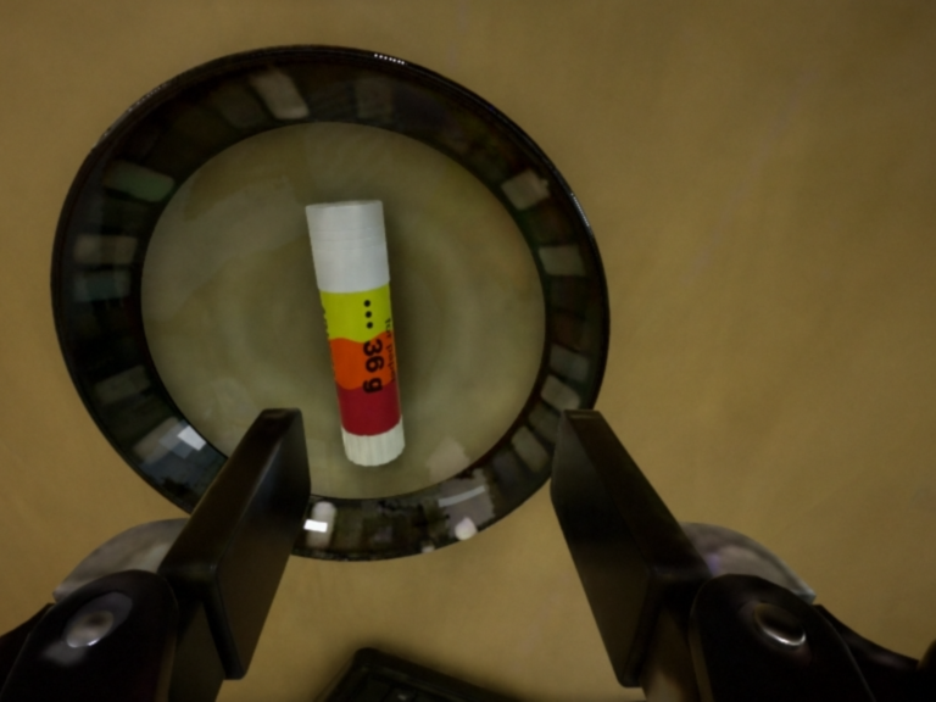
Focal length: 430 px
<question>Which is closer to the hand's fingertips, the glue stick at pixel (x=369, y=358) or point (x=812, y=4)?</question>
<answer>the glue stick at pixel (x=369, y=358)</answer>
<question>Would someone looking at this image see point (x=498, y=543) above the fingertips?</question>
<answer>no</answer>
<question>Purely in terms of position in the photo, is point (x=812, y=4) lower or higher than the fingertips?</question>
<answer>higher</answer>
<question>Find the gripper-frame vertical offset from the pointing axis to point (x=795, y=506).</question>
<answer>14.3 cm down</answer>
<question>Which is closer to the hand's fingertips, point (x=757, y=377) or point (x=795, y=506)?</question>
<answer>point (x=757, y=377)</answer>
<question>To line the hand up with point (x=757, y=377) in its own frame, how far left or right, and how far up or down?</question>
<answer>17.8 cm right; 5.2 cm down</answer>
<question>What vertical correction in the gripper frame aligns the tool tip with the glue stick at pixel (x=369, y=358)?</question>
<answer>2.0 cm down</answer>
